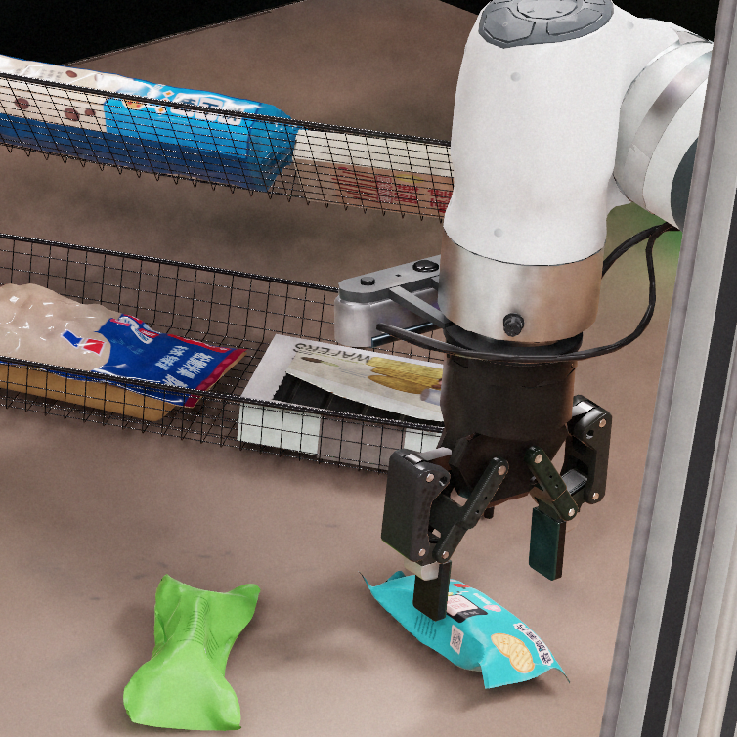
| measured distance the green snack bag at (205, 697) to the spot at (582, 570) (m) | 0.3 |
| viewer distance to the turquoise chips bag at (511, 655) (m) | 1.7 |
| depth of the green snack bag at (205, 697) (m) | 1.7 |
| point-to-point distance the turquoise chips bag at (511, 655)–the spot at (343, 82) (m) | 0.9 |
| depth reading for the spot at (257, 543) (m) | 1.8 |
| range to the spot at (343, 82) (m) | 2.5 |
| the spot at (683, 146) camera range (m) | 1.6 |
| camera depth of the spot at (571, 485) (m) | 1.7 |
